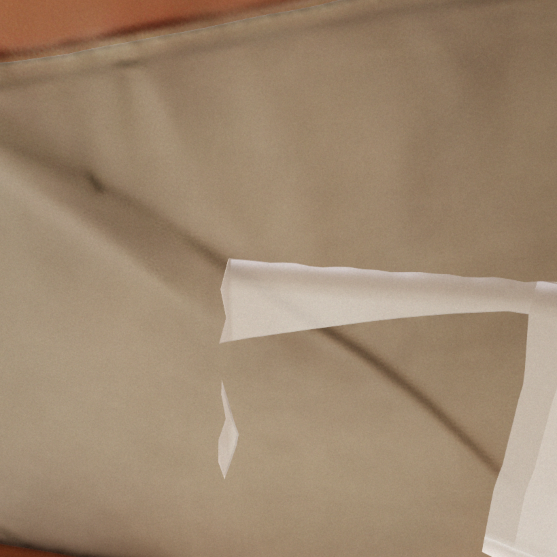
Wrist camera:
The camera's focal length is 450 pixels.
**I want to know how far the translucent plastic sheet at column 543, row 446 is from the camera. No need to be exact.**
14 centimeters

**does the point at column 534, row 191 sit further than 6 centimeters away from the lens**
yes

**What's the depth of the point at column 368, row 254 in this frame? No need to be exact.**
13 centimeters

